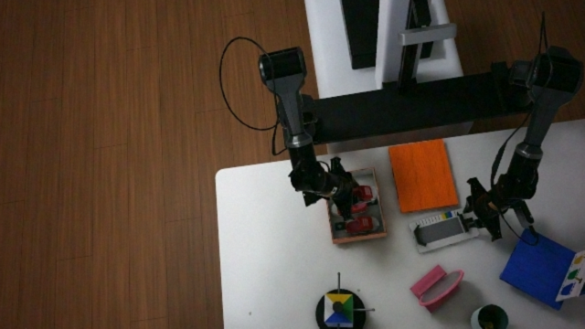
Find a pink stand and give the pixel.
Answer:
(441, 273)

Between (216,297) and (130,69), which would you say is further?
(130,69)

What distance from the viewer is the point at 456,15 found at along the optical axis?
2.55 metres

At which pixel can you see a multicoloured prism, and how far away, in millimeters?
(342, 303), 1215 millimeters

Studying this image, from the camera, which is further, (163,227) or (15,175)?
(15,175)

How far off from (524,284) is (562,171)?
0.36 meters

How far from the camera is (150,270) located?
229.5 cm

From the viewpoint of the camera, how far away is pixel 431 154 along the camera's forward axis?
60.00 inches

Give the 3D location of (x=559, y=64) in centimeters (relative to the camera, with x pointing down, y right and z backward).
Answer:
(-20.1, 53.8, -109.4)

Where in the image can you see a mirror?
[433, 291]

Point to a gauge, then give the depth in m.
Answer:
[453, 232], 1.456 m

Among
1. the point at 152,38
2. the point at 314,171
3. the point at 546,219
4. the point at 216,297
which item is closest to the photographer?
the point at 314,171

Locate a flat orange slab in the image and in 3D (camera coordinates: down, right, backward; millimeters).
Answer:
(433, 182), at (49, 389, -1497)

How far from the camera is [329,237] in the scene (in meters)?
1.50

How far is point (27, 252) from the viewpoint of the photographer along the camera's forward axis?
238.5cm

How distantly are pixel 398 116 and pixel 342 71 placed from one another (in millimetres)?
344

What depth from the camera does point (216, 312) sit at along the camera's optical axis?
2206 millimetres

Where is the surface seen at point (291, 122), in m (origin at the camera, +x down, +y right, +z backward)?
(-0.091, -0.003, -1.159)

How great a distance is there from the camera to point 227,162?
2424 mm

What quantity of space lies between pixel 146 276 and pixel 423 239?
1.30 meters

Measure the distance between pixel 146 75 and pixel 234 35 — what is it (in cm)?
46.7

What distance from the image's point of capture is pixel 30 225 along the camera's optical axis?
95.57 inches
